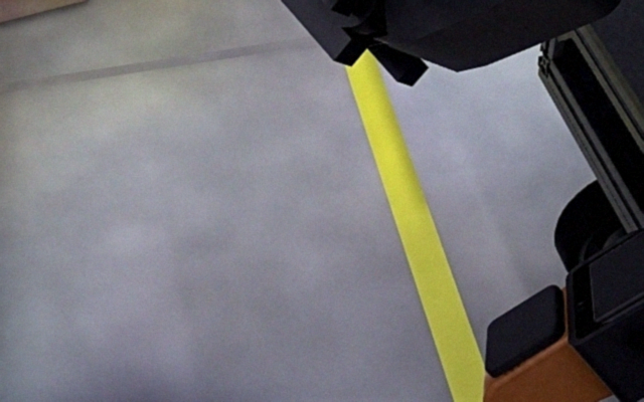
Question: From where this photo was taken, how far away is pixel [14, 90]? No need to be exact.
Answer: roughly 1.6 metres

Question: How far does the camera sit from pixel [239, 250]? No need to be exact.
Answer: roughly 1.4 metres

Question: How far off is pixel [9, 299] from whoever took this picture? No need to be exact.
Answer: roughly 1.4 metres

